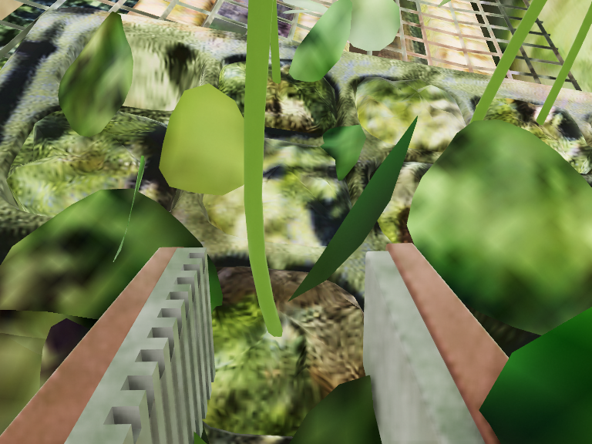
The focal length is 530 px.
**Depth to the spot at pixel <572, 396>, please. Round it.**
3 centimeters.

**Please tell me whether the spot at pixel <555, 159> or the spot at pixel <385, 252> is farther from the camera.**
The spot at pixel <555, 159>.

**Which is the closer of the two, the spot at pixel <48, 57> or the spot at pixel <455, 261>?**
The spot at pixel <455, 261>.

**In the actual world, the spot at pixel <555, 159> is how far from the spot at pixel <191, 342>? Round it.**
9 centimeters.

